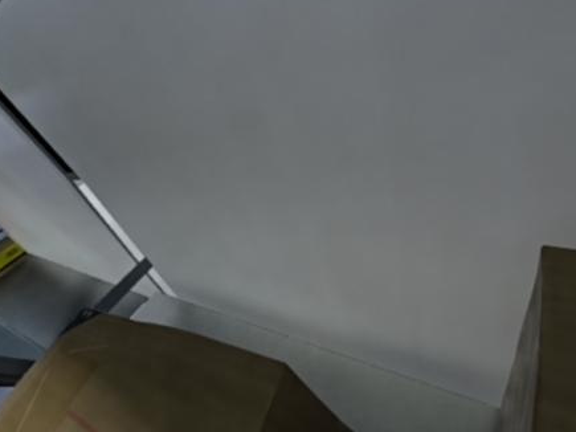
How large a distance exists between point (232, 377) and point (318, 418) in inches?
1.57

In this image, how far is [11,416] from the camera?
4.86 inches

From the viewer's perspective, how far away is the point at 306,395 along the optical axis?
104 millimetres

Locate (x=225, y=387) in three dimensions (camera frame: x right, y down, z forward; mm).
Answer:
(-21, 57, 94)

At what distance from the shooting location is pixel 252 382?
0.304 ft

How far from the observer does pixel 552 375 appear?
0.359 feet

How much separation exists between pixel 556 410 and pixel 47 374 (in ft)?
0.696

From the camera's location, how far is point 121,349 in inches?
5.08

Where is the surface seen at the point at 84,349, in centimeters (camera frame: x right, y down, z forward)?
(-10.4, 6.8, 14.0)

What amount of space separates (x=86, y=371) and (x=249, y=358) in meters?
0.087

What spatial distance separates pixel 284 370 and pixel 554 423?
8.8 cm

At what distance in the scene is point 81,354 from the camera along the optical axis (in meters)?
0.137

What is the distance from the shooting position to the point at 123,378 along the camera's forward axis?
4.51 inches

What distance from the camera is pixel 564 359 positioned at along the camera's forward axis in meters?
0.113

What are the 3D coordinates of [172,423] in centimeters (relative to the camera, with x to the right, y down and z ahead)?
(-3.8, 6.9, 9.1)

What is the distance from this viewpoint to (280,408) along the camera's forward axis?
9.0cm
